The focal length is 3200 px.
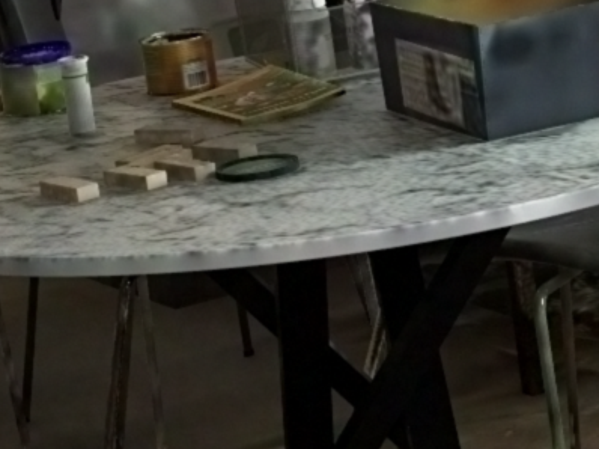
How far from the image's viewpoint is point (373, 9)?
3.414m

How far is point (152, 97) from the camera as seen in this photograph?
3715 millimetres

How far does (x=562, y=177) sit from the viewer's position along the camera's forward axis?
3.005 m

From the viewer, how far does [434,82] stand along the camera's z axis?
329.8cm

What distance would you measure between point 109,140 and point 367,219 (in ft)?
2.017

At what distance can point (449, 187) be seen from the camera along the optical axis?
302.8 cm

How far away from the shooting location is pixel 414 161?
316.3cm

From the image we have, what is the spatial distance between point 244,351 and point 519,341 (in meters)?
0.644

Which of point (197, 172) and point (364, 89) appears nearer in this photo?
point (197, 172)

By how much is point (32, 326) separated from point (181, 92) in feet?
4.977

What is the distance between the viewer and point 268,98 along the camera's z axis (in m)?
3.547

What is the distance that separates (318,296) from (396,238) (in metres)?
0.397

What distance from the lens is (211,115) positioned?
3.531 meters

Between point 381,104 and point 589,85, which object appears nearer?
point 589,85

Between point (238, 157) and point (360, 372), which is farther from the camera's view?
point (360, 372)

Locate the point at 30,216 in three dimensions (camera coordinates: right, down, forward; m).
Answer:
(-0.265, -0.008, 3.164)

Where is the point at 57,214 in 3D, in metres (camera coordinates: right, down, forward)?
(-0.237, -0.010, 3.153)

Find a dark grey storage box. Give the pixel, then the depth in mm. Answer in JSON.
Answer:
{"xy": [491, 67], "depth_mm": 3191}
